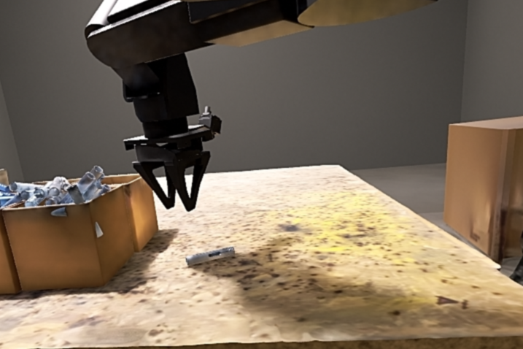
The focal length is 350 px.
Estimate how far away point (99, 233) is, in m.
0.434
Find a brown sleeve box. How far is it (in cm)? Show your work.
Pixel: (47, 264)
Endpoints: (63, 204), (78, 287)
Size in the image = √((78 - 63)² + (287 - 204)²) = 84 px
Physical size ≈ 11.0 cm
Depth = focal length · physical size / size in the image = 350 · 11.0 / 84 = 45.8 cm
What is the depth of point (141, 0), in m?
0.304
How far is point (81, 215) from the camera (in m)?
0.421
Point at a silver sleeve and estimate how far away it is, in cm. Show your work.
Pixel: (224, 252)
Endpoints: (186, 261), (234, 250)
Size in the image = √((234 - 186)² + (261 - 250)²) = 49 px
Physical size ≈ 7.0 cm
Depth = focal length · physical size / size in the image = 350 · 7.0 / 49 = 50.0 cm
